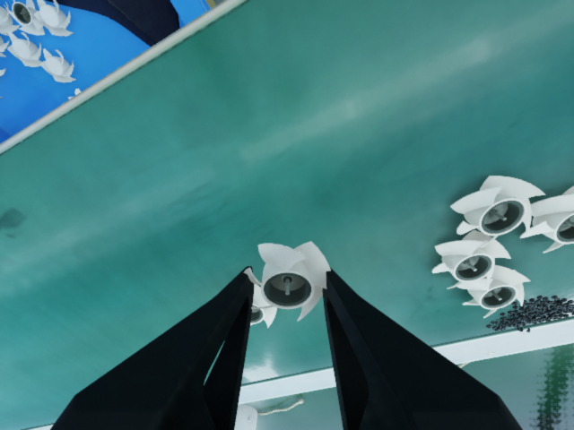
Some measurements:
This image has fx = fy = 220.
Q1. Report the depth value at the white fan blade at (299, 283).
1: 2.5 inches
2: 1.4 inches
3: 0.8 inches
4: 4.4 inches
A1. 4: 4.4 inches

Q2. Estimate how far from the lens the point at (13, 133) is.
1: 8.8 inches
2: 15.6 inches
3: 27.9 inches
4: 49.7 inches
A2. 2: 15.6 inches

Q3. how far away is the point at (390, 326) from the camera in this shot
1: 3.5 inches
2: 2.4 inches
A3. 2: 2.4 inches

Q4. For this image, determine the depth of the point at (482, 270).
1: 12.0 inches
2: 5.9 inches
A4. 2: 5.9 inches

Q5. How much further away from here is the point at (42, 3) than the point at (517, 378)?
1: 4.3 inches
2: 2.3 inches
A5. 2: 2.3 inches

